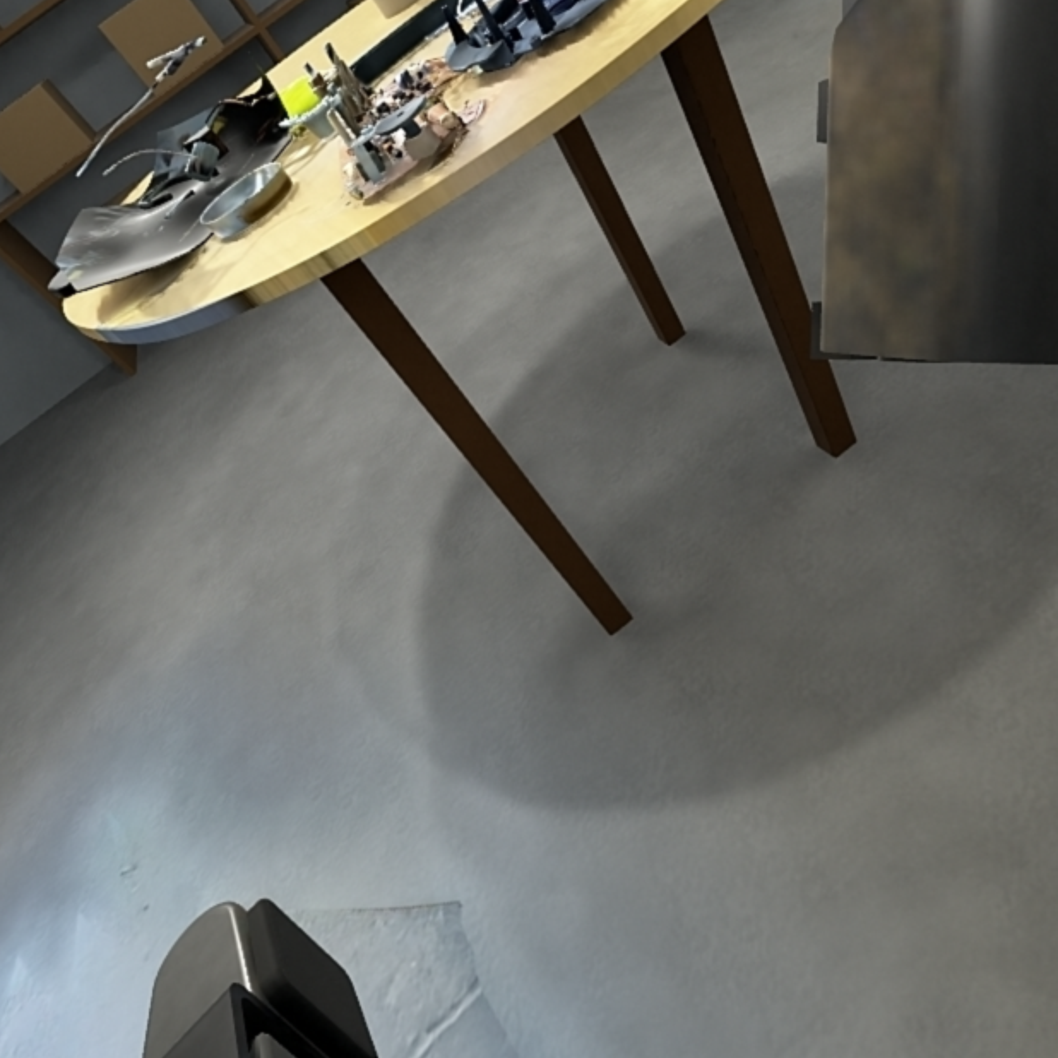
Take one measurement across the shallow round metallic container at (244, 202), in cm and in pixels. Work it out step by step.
Actual size ≈ 8.8 cm
Endpoints: (210, 229), (285, 172)
Apparent size = √((285 - 210)² + (229 - 172)²) = 94 px
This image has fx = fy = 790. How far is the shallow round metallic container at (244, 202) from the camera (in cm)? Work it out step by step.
Depth = focal length · actual size / apparent size = 790 · 8.8 / 94 = 74.0 cm
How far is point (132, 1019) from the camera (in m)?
1.154
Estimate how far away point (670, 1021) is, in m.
0.835
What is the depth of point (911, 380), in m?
1.246
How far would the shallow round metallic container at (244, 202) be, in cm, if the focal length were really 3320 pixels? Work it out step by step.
Depth = focal length · actual size / apparent size = 3320 · 8.8 / 94 = 310.8 cm
